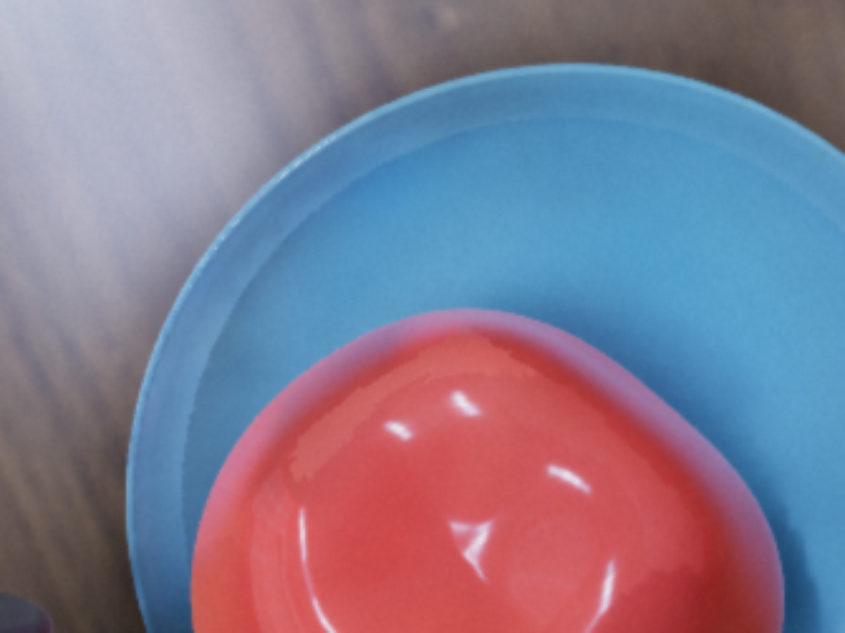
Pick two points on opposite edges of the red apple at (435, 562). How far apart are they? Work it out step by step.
True span ≈ 5.1 cm
Edge pixels: (191, 562), (778, 562)
Apparent span = 778 - 191 = 587 px
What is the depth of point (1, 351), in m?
0.161
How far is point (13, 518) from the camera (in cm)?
16.5
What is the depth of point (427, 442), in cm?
10.8
